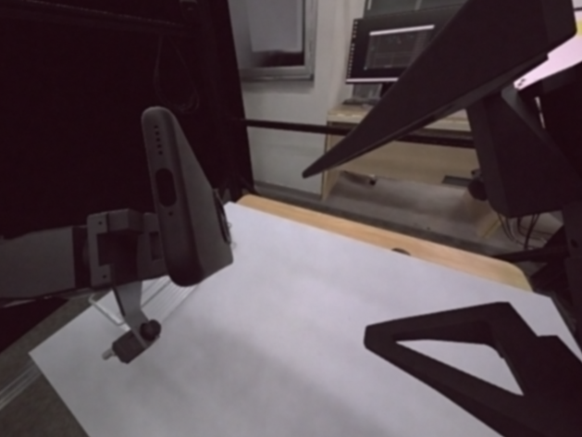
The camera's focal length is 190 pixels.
Say the depth of the black phone case near (196, 232).
Options: 7.6 cm | 13.6 cm | 24.3 cm
7.6 cm
Of the spot at pixel (369, 289) and the spot at pixel (191, 144), which has the smaller depth?
Options: the spot at pixel (191, 144) | the spot at pixel (369, 289)
the spot at pixel (369, 289)
Camera distance of the spot at pixel (383, 336)?
Options: 16.5 cm | 10.7 cm
10.7 cm
